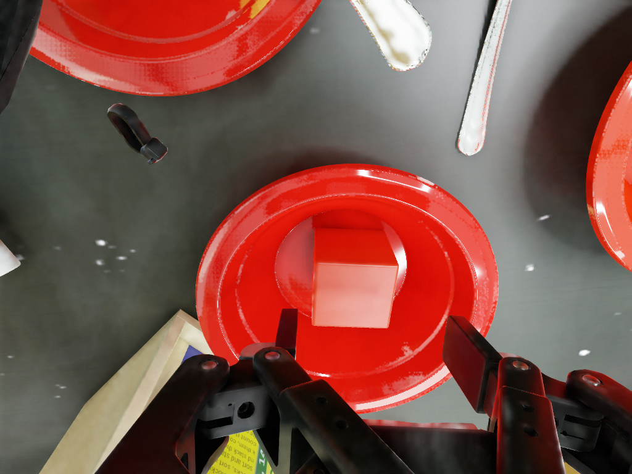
Query: what's the real distance the silver utensil near [482, 92] to the point at [23, 341]
Result: Around 14.6 inches
Query: depth from camera for the silver utensil near [482, 92]
Result: Around 8.1 inches
Query: For the point at [37, 342] and the red block near [347, 265], whose distance to the camera is larger?
Result: The point at [37, 342]
Query: Please compare the point at [51, 250] and the point at [611, 32] and say which is nearer to the camera.
Result: The point at [611, 32]
Query: Tell me which of the point at [563, 258] and the point at [207, 332] is more distant from the lens.
Result: The point at [563, 258]
Query: For this image, determine the depth of the point at [186, 165].
Result: Around 8.9 inches
